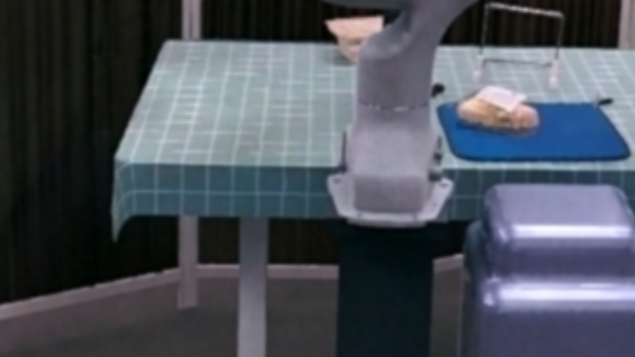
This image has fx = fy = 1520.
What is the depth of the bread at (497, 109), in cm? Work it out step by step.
True size ≈ 14.6 cm
Edge pixels: (457, 100), (541, 120)
Size in the image = √((541 − 457)² + (120 − 100)²) = 86 px
Distance = focal length × true size / size in the image = 1520 × 14.6 / 86 = 258.0 cm
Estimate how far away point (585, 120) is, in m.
2.66
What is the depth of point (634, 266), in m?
2.13
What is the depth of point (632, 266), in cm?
212.5
